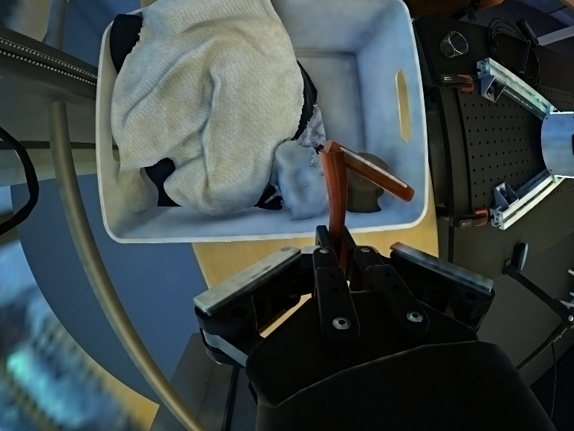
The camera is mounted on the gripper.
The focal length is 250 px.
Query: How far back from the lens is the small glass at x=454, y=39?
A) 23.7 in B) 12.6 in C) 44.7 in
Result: B
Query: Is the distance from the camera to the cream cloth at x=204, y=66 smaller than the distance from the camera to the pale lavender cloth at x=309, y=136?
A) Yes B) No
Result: A
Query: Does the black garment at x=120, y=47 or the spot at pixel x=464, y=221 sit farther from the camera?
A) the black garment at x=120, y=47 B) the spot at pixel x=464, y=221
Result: B
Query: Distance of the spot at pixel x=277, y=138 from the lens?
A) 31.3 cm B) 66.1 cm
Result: A
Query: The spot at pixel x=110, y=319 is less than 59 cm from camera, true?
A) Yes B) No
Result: A
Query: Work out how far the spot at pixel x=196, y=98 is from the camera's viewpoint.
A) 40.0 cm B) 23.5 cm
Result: B
